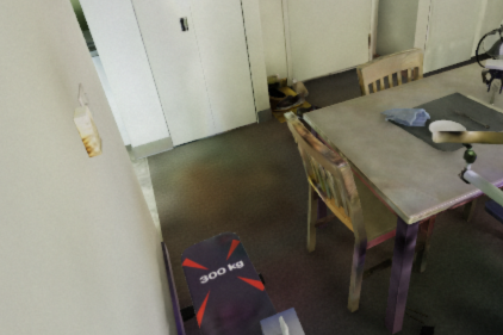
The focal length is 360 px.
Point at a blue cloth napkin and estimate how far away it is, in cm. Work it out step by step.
Location: (415, 115)
Opposite edges: (386, 117), (429, 117)
Span in the image = 429 - 386 = 43 px
Physical span ≈ 18.2 cm
Depth = focal length * physical span / span in the image = 360 * 18.2 / 43 = 152.4 cm
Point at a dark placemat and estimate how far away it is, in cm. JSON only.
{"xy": [438, 112], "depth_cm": 163.4}
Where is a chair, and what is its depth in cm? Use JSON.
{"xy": [365, 206], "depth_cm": 160.7}
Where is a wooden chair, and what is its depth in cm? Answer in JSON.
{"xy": [373, 70], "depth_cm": 187.9}
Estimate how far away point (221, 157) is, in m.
2.808
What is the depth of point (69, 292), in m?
0.521
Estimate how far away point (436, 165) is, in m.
1.341
